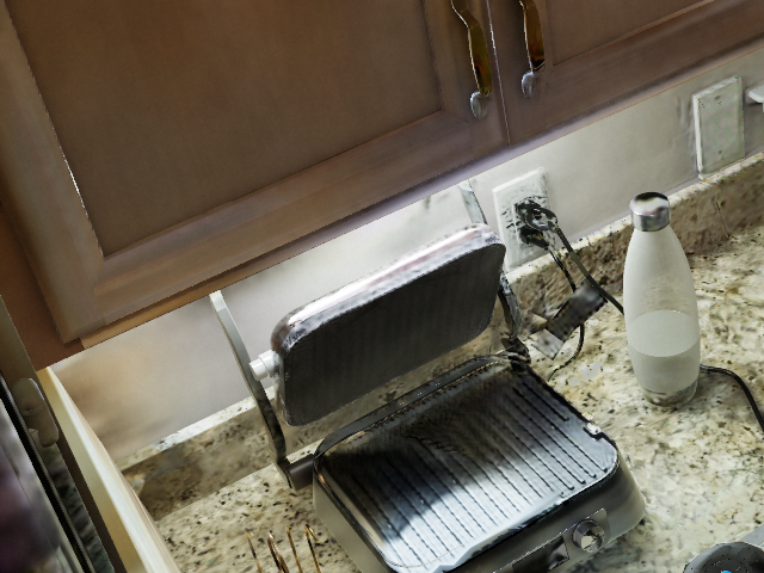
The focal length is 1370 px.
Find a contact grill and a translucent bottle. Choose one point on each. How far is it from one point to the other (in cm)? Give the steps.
Contact grill: pixel (468, 445), depth ≈ 151.6 cm
Translucent bottle: pixel (667, 276), depth ≈ 151.8 cm
Gap in the image plane ≈ 29.0 cm
Depth gap = 151.8 - 151.6 = 0.2 cm
Distance = √(gap in the image plane² + depth gap²) = √(29.0² + 0.2²) = 29.0 cm
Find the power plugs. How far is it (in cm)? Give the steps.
Position in the image: (531, 233)
Edges: (536, 201), (541, 248)
Apparent size = √((541 - 536)² + (248 - 201)²) = 47 px
Physical size ≈ 5.7 cm
Depth = focal length × physical size / apparent size = 1370 × 5.7 / 47 = 166.1 cm
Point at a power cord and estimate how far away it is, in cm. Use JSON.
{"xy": [573, 254], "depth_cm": 163.9}
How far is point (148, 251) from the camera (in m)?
1.11
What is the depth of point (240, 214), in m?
1.14
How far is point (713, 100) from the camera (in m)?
1.76
